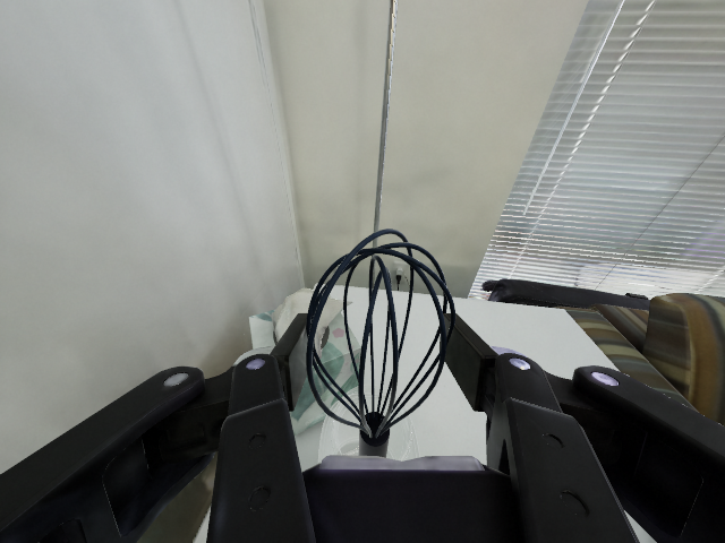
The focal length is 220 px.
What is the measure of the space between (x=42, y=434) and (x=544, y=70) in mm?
1157

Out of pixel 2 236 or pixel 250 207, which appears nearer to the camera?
pixel 2 236

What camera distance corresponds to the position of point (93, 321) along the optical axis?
0.294 m

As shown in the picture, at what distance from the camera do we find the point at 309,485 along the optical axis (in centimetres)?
3.7

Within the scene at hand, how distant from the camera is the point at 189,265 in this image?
17.03 inches

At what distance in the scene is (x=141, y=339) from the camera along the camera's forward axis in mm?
356

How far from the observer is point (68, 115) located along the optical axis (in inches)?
9.97

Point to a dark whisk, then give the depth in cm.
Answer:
[373, 423], 15.5 cm

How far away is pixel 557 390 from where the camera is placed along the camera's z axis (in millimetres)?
62

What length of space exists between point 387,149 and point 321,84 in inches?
10.51

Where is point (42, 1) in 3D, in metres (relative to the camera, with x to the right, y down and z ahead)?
(-0.327, -0.276, 0.227)

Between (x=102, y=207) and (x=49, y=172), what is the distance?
0.054m

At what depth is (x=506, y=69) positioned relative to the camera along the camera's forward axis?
23.22 inches

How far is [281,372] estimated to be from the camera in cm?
6.9

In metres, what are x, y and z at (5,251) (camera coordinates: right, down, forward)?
(-0.354, -0.020, 0.220)

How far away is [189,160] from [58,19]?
0.183 meters

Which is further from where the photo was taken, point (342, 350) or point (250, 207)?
point (250, 207)

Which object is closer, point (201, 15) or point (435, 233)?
point (201, 15)
